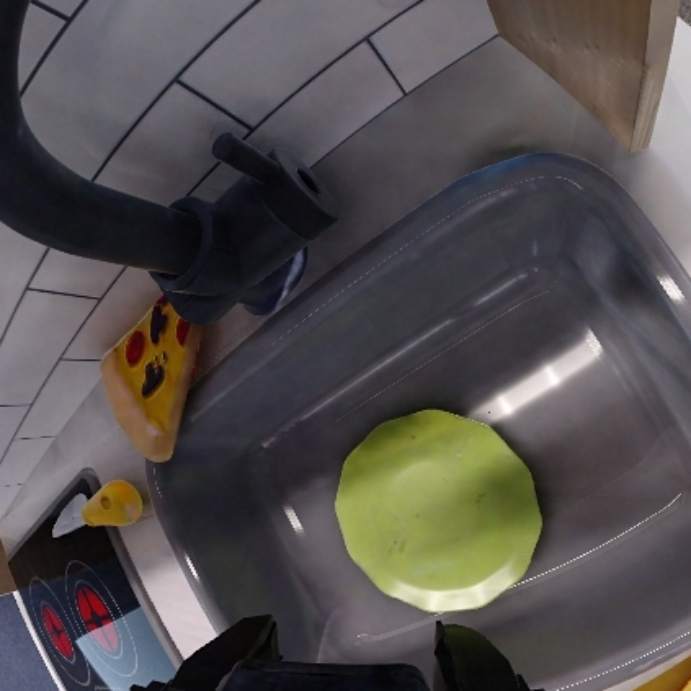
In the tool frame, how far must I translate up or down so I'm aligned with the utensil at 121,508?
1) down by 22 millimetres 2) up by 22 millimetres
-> 2
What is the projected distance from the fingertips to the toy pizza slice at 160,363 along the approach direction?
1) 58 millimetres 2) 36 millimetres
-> 1
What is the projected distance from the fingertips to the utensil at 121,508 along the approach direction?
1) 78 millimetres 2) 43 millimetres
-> 1
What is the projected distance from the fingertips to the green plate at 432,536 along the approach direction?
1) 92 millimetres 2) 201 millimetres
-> 1
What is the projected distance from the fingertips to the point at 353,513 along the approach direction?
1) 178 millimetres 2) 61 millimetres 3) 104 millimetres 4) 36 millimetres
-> 3
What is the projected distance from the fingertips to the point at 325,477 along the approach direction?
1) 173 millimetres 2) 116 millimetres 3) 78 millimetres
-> 2
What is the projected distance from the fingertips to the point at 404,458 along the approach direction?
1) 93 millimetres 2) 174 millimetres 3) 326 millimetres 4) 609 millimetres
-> 1
